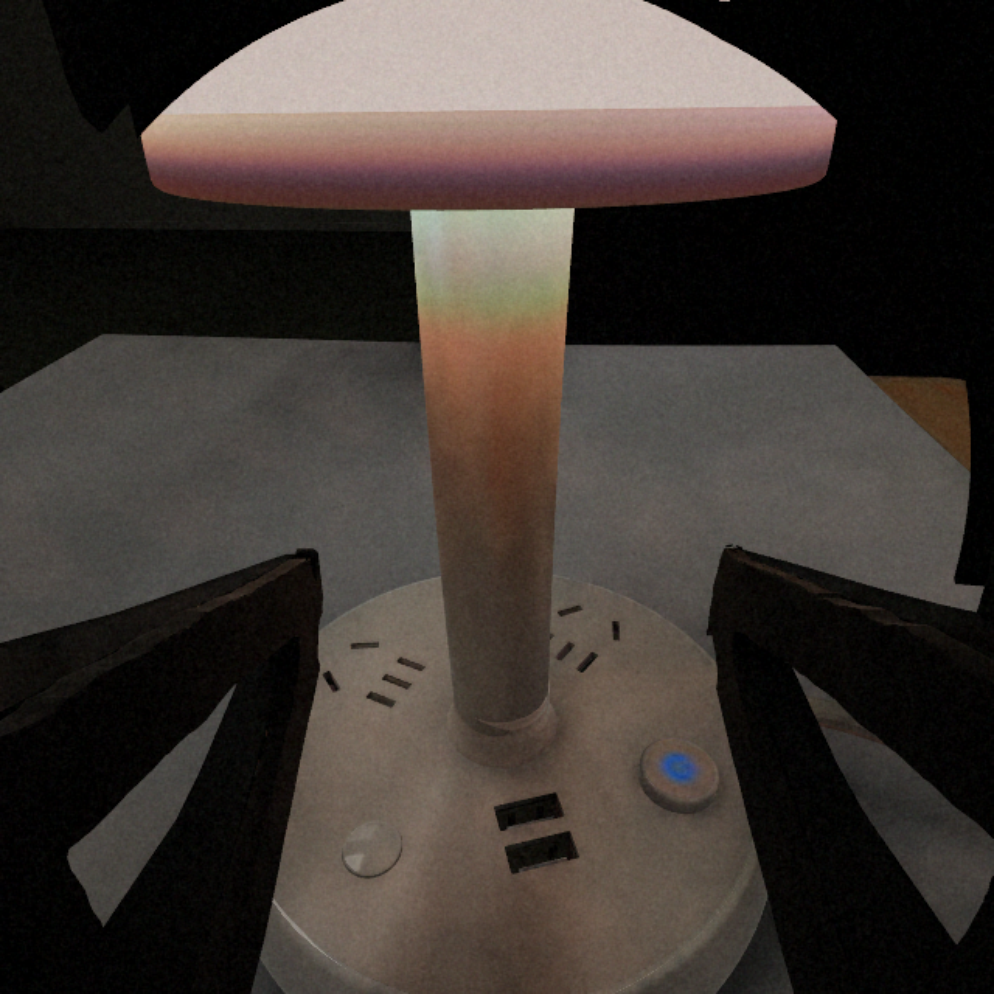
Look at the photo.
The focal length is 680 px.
gripper has to go right for the spot at pixel [0, 586]? Write 1 for yes and 0 for no.

0

What lateral offset separates the spot at pixel [563, 479] from the gripper's fingertips? Roughly is fine. Reply in plain English.

3 cm to the right to line up with the spot at pixel [563, 479].

gripper has to go right for the spot at pixel [578, 359]? Write 1 for yes and 0 for no.

1

